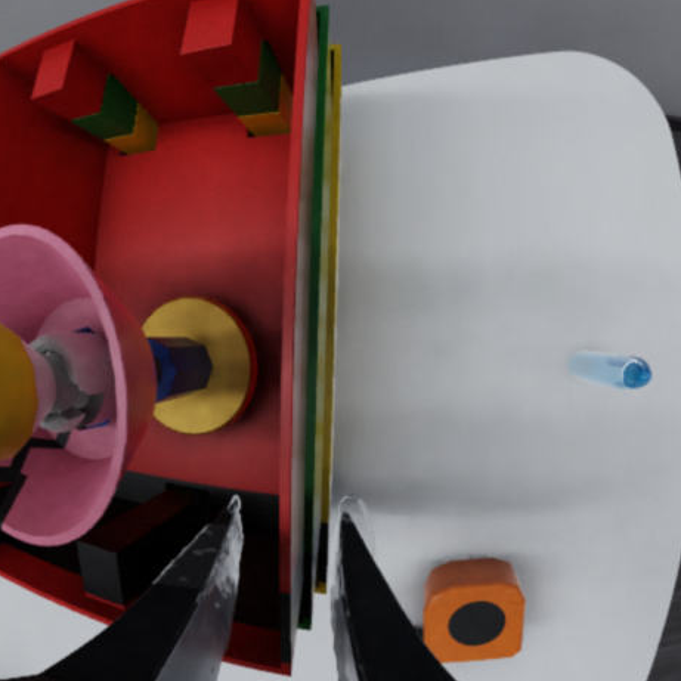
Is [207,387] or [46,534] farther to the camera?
[207,387]

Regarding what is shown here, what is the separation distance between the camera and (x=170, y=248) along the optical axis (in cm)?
17.1

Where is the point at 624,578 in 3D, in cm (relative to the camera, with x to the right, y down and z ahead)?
(14.6, 12.3, 18.4)

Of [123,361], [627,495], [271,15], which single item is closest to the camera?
[123,361]

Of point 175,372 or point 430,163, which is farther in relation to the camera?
point 430,163

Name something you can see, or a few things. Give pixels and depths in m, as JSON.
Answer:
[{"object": "yellow crate", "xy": [325, 489], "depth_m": 0.140}, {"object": "tape measure", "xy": [474, 621], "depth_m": 0.172}]

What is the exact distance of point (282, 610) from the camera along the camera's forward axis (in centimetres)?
9.6

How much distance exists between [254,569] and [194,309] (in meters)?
0.094

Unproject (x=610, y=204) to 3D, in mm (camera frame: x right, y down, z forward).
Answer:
(128, -63, 185)

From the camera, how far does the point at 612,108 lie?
0.183m

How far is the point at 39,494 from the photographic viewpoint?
91mm

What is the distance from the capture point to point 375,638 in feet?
0.211

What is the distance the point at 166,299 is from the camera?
171mm

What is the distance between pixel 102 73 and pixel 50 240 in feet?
0.332

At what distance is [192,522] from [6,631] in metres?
0.302

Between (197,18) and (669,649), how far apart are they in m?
1.367

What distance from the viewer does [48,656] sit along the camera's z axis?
0.251m

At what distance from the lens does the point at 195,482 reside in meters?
0.170
